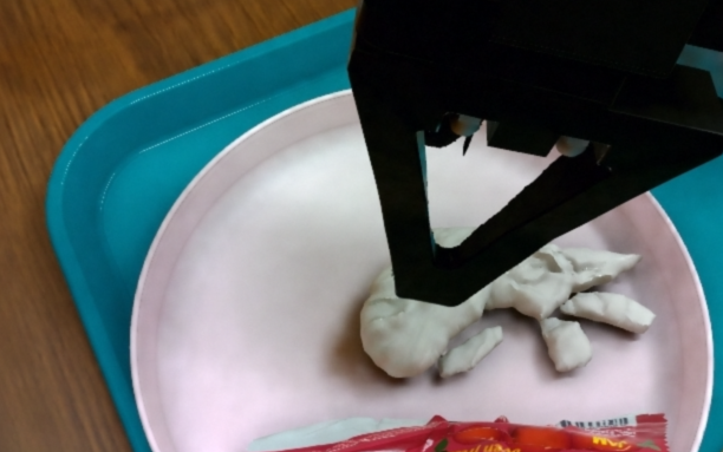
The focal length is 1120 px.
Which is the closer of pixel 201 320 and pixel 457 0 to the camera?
pixel 457 0

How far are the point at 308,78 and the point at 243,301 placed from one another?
96mm

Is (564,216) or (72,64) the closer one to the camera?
(564,216)

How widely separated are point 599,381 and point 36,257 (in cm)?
19.9

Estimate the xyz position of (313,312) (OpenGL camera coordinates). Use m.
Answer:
(-0.016, -0.029, -0.379)

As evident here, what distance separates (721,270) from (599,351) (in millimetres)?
57

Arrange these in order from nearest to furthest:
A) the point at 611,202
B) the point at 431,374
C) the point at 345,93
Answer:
1. the point at 611,202
2. the point at 431,374
3. the point at 345,93

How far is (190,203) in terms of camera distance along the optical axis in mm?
379

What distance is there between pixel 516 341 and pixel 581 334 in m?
0.022

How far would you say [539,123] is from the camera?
189 mm

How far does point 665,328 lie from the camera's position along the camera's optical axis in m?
0.376

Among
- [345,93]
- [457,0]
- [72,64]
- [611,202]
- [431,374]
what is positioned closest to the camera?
[457,0]

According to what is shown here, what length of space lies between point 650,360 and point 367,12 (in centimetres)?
23.0

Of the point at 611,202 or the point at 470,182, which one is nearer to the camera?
the point at 611,202

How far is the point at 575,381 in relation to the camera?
36.9 cm

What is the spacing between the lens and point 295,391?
14.41 inches

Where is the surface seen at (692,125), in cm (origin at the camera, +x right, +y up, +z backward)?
(5.6, 1.7, -18.9)

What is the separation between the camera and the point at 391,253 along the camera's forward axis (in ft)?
0.761

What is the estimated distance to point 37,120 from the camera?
423mm

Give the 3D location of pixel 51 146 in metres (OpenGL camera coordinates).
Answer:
(-0.116, 0.029, -0.418)

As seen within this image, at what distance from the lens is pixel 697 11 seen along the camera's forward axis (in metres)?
0.173

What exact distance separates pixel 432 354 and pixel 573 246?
71mm

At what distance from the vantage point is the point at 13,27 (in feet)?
1.455
